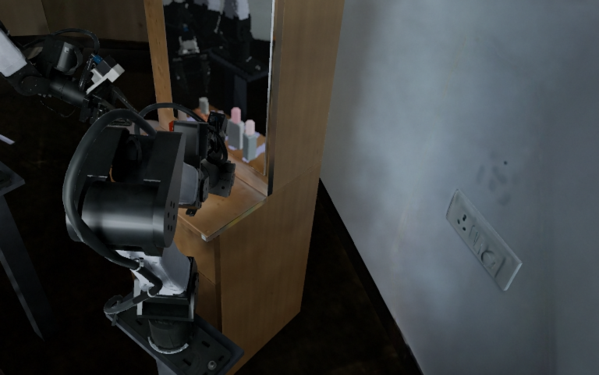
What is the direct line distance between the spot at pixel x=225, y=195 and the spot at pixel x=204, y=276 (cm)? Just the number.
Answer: 28.9
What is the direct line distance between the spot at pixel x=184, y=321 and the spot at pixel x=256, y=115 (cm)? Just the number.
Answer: 41.8
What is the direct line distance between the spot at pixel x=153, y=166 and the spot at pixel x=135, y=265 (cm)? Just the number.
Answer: 11.2
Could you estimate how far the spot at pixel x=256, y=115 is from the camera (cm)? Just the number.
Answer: 94.7
